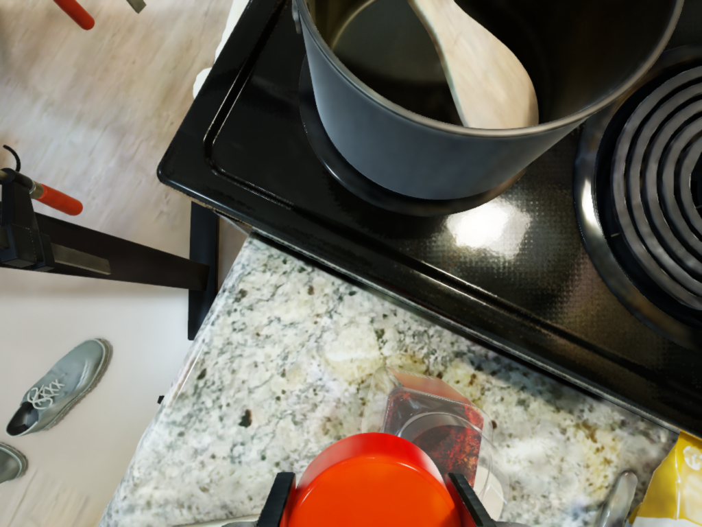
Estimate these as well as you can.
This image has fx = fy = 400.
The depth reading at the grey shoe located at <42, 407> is 1049 millimeters.
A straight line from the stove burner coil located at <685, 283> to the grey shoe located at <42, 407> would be 1351 millimeters long.
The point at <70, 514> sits 1112 millimeters from the camera.
